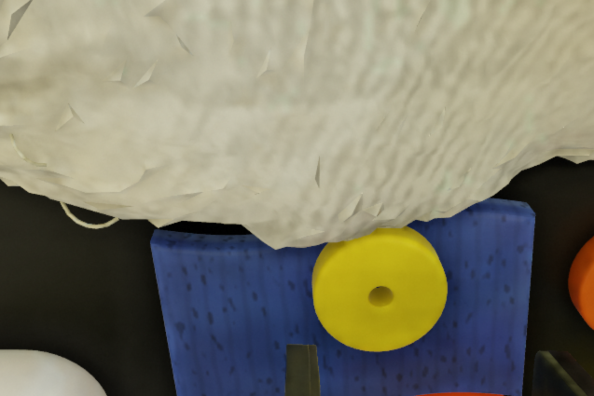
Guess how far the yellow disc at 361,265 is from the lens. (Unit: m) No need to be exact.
Roughly 0.19 metres from the viewpoint.
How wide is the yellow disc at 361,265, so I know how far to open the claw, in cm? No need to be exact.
Roughly 4 centimetres.
